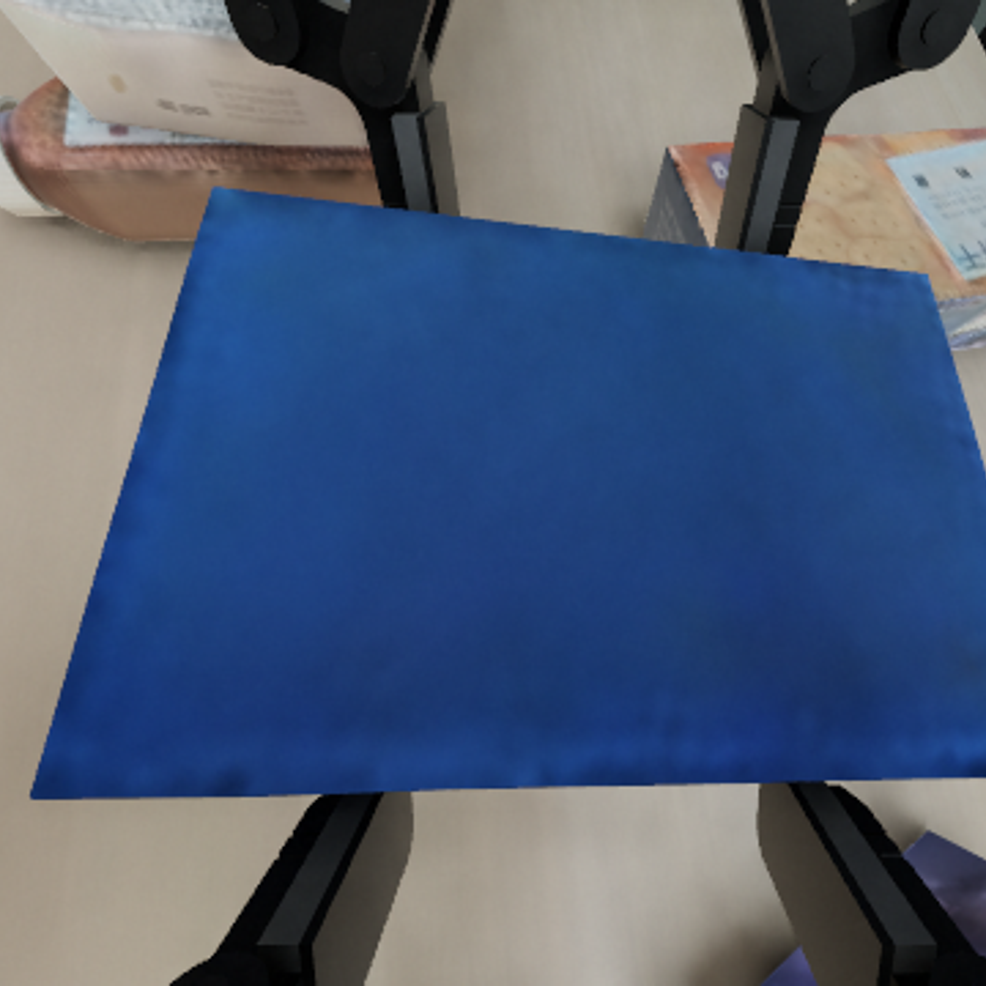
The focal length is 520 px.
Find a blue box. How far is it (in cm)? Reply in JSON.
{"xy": [477, 554], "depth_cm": 8.6}
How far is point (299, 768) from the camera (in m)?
0.073
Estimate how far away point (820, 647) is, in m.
0.089
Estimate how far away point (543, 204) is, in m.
0.276
